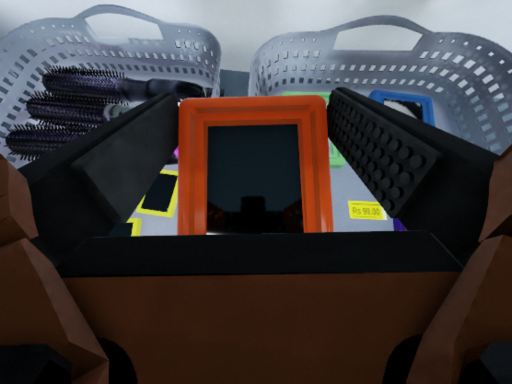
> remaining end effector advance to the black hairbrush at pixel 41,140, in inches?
3.0 inches.
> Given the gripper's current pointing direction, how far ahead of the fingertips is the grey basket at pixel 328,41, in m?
Close to 0.144 meters.
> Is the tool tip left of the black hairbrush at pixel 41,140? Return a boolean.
false
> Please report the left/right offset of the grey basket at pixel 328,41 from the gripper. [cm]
Maybe 8.5 centimeters to the right.
